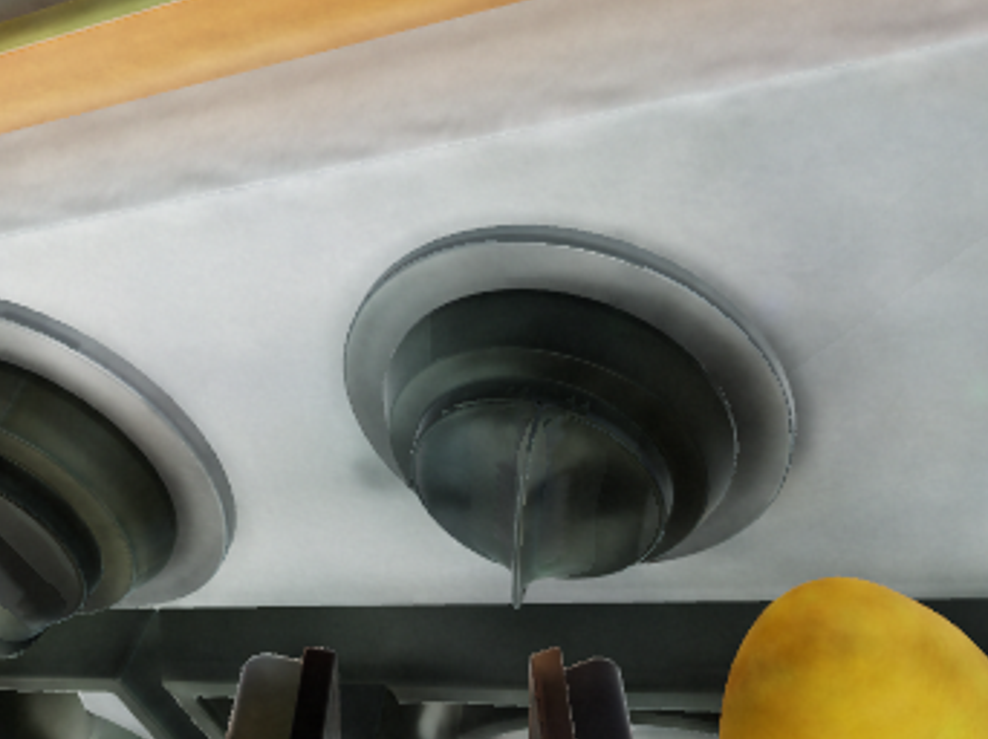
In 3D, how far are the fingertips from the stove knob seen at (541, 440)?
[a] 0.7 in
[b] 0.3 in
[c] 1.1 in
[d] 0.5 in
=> c
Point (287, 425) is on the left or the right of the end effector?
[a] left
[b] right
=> a
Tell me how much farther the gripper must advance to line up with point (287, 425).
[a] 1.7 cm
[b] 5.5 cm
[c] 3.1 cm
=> b
